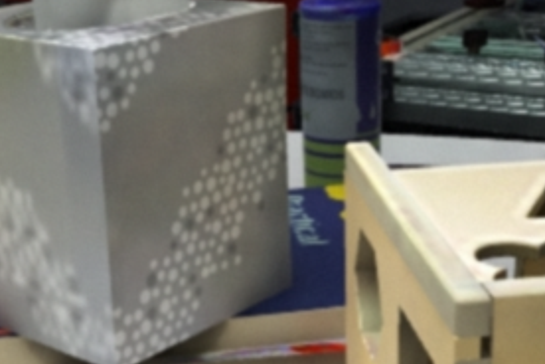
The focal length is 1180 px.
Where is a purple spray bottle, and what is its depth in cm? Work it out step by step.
Position in the image: (338, 60)
Edge pixels: (300, 50), (381, 50)
Apparent size = 381 - 300 = 81 px
Actual size ≈ 5.0 cm
Distance = focal length * actual size / apparent size = 1180 * 5.0 / 81 = 72.8 cm
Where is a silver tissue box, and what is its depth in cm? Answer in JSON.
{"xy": [62, 147], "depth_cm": 45.0}
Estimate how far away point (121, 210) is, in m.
0.449
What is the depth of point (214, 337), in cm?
51.2
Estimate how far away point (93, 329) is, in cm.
46.6
